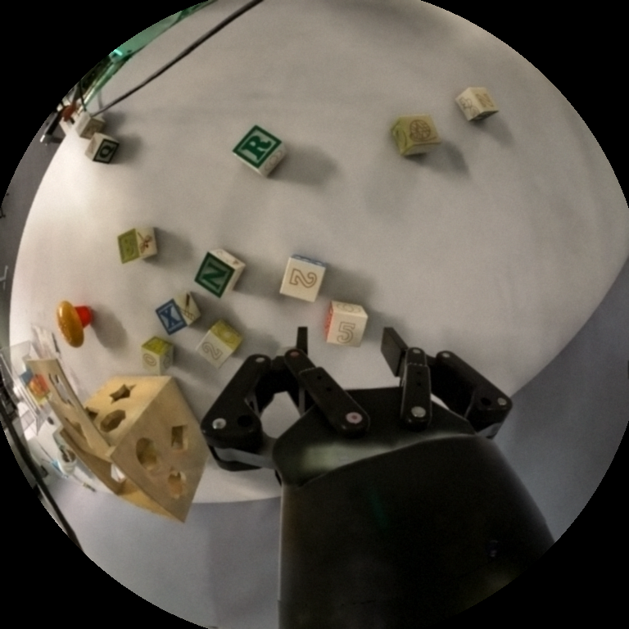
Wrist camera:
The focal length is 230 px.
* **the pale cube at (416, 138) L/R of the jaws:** Right.
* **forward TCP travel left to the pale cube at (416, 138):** 0.017 metres.
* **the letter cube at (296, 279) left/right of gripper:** Left.
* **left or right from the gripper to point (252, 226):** Left.
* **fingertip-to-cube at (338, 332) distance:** 0.017 metres.
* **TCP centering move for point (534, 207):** Right: 0.255 metres, then up: 0.144 metres.
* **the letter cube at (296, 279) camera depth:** 0.177 metres.
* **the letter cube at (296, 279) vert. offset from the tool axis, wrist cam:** Up: 0.041 metres.
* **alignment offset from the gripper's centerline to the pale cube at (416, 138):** Right: 0.060 metres, then up: 0.165 metres.
